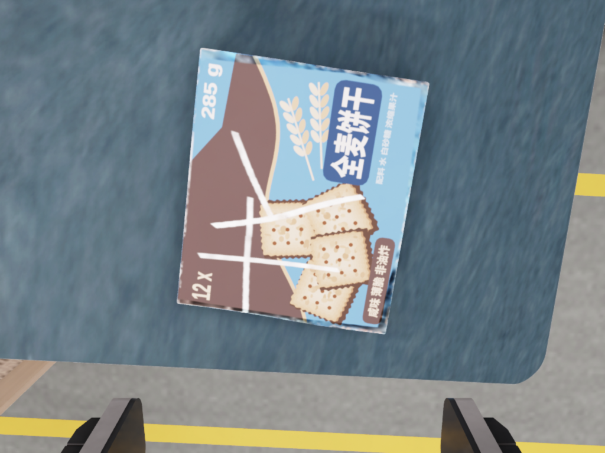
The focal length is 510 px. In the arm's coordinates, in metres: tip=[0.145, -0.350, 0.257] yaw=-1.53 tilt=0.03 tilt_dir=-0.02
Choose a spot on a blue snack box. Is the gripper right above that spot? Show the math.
Blue snack box: at (254, 219)
Spot straight below the gripper: (297, 246)
Error right in the picture ≈ -0.027 m
Error up in the picture ≈ 0.018 m
Picture right, in the arm's axes = (cos(yaw), sin(yaw)) = (cos(-1.53), sin(-1.53)) = (0.041, -0.999)
Picture up, in the arm's axes = (-sin(yaw), cos(yaw)) = (0.999, 0.041)
Move = error right × picture right + error up × picture up = -0.027 × (0.041, -0.999) + 0.018 × (0.999, 0.041) = (0.017, 0.028) m
Goal = tip + move = (0.145, -0.350) + (0.017, 0.028) = (0.162, -0.322) m
Length of the move = √(0.017² + 0.028²) = 0.033 m
Lined up (within 0.02 m)? 0.033 ≥ 0.02, so no
